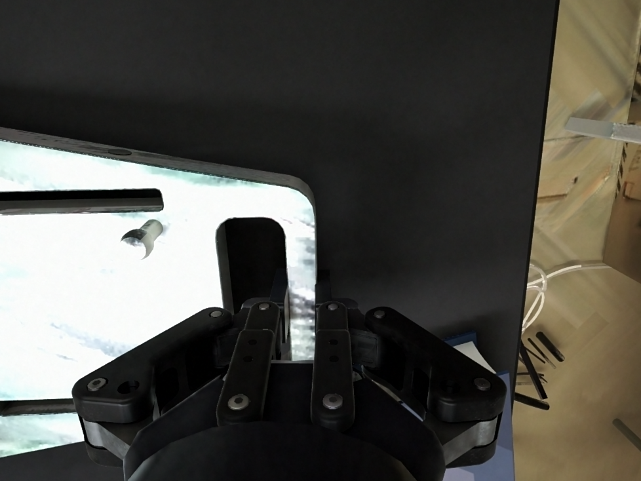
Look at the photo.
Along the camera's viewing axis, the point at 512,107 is 22.8 cm out.
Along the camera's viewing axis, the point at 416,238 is 24.9 cm out.
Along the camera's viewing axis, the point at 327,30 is 20.1 cm out.
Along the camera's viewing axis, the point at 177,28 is 19.2 cm out.
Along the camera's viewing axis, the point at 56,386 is 21.0 cm out.
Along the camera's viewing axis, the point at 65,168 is 17.0 cm out.
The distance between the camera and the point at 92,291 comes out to 19.1 cm.
